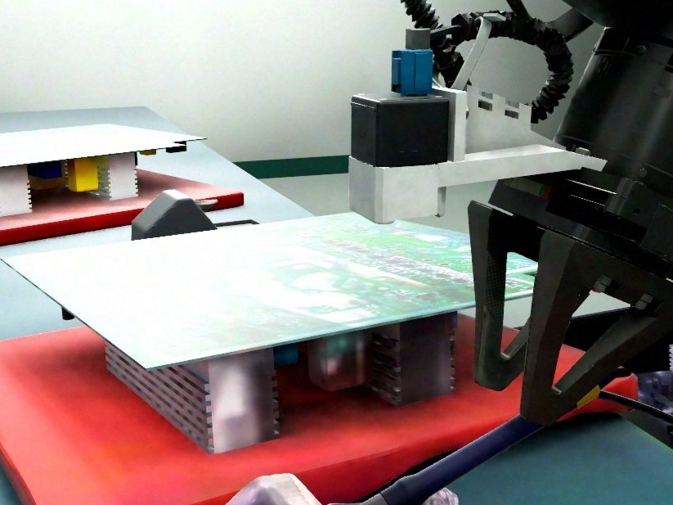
Operator: Based on this photo, what's the distance between the green circuit board at (218, 341) and point (168, 426) (inches)? Reply in plain English.
Robot: About 4 inches.
Operator: Find the distance between the green circuit board at (218, 341) and the camera. [inches] Reply in plain English.
Robot: Roughly 20 inches from the viewpoint.
Operator: Please report the distance between the lens and point (195, 377). [inches] Reply in plain English.
Robot: Depth: 21 inches.
Operator: What distance is point (170, 255) from the camera at (inches)? Reply in plain English.
Robot: That's 29 inches.
Operator: How far away does point (624, 472) sit from the point where this was shot (inches)? Reply in plain English.
Robot: Looks like 22 inches.
Operator: So how far is point (624, 472) from point (38, 446) (inches)? Reply in plain English.
Robot: Roughly 14 inches.
Operator: Is it the case that point (168, 426) is closer to the camera than point (511, 6)? (Y/N)
Robot: N.
Operator: camera to point (404, 434) distance pls
[inches] Reply in plain English.
Robot: Depth: 22 inches.
